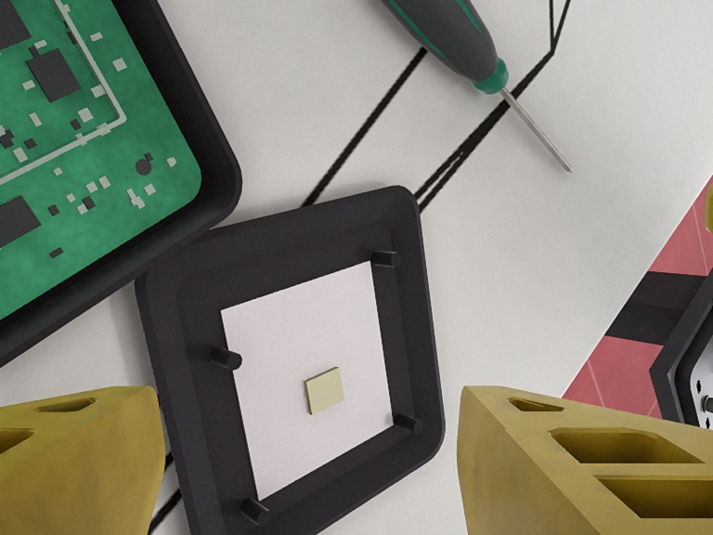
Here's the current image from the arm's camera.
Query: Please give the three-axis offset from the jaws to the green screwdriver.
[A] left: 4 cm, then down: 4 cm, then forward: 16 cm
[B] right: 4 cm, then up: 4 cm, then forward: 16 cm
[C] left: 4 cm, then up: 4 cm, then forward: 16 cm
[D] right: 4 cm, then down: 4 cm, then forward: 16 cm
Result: [B] right: 4 cm, then up: 4 cm, then forward: 16 cm
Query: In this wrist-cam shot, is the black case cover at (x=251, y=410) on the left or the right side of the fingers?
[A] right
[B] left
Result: [B] left
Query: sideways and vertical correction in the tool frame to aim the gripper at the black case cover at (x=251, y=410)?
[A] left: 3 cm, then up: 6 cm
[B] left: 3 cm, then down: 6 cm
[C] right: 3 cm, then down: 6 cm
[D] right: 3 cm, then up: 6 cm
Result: [B] left: 3 cm, then down: 6 cm
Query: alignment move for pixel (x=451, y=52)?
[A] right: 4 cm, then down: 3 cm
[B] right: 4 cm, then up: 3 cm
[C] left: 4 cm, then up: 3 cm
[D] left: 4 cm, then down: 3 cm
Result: [B] right: 4 cm, then up: 3 cm
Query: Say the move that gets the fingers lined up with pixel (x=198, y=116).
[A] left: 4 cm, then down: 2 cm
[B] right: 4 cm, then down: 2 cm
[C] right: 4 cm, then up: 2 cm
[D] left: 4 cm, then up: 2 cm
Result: [D] left: 4 cm, then up: 2 cm
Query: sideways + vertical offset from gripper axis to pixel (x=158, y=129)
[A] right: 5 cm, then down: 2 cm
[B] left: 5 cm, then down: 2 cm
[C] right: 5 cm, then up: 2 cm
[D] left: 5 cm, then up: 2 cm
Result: [D] left: 5 cm, then up: 2 cm
